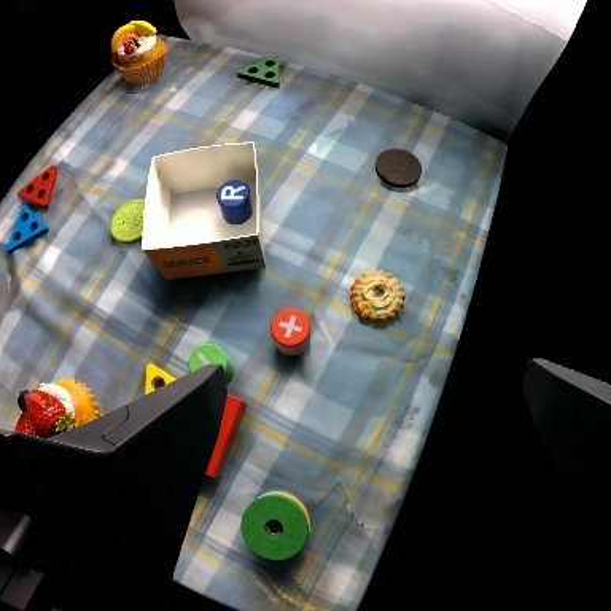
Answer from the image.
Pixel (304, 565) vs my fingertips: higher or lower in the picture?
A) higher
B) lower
B
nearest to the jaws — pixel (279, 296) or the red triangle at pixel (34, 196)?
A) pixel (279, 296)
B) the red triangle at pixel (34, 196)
A
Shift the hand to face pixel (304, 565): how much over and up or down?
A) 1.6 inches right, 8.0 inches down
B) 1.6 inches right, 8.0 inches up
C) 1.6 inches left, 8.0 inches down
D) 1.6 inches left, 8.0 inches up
C
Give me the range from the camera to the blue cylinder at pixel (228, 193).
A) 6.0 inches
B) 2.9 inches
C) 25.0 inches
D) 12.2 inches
D
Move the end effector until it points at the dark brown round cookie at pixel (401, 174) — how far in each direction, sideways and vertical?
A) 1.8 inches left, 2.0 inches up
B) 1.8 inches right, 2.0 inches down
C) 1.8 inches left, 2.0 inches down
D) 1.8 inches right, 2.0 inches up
D
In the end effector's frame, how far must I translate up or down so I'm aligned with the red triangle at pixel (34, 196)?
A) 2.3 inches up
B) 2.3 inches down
A
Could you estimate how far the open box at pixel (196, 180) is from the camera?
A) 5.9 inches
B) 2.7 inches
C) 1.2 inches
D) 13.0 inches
D
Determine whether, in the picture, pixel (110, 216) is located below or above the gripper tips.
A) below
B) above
B
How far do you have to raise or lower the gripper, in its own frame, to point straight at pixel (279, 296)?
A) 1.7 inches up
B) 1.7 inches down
B
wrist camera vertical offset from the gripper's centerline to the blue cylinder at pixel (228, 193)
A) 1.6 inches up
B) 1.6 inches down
A
